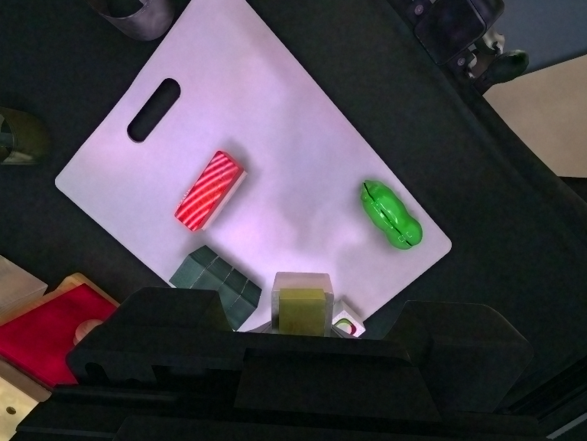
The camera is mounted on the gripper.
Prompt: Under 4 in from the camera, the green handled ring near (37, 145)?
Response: no

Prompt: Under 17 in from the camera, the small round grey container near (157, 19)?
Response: yes

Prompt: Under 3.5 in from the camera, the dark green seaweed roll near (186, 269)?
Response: no

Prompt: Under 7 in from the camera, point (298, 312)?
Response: yes

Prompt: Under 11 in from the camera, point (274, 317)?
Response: yes

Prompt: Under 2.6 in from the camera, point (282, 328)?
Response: no

